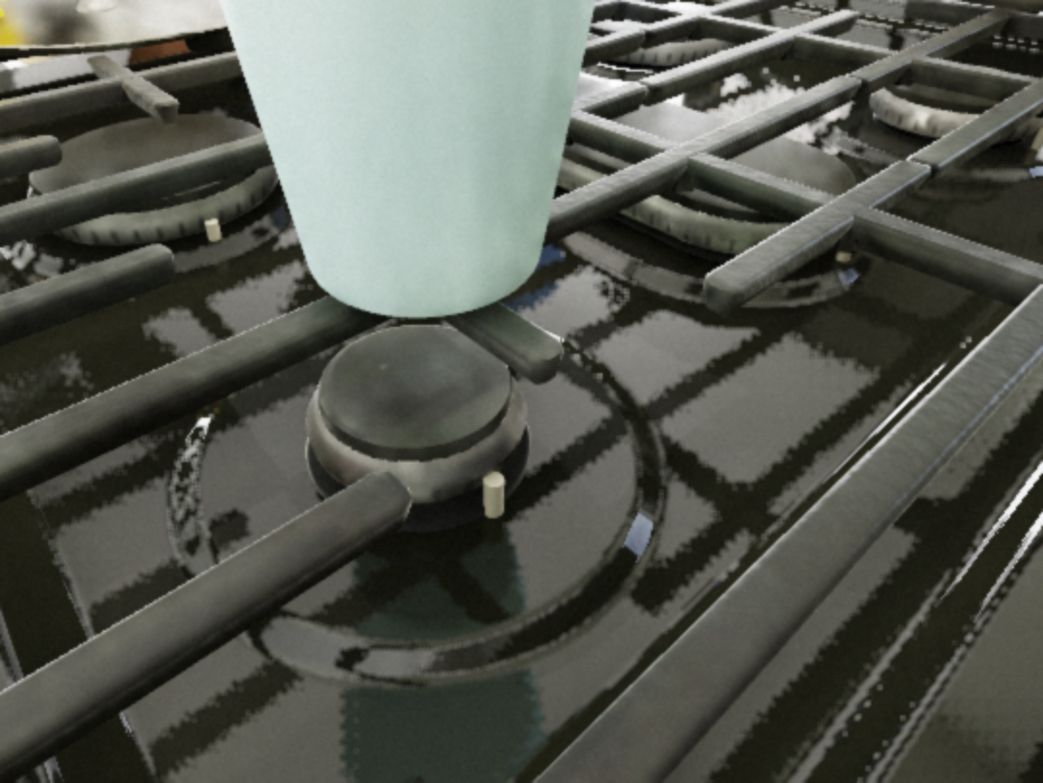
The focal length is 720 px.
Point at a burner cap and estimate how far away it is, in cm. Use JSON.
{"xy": [449, 397], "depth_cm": 18.4}
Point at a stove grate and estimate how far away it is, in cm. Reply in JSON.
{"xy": [657, 29], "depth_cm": 34.2}
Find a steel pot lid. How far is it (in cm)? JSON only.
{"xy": [163, 10], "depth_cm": 36.5}
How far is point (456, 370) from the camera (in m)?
0.193
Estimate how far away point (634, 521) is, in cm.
18.3
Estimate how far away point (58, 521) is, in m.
0.189
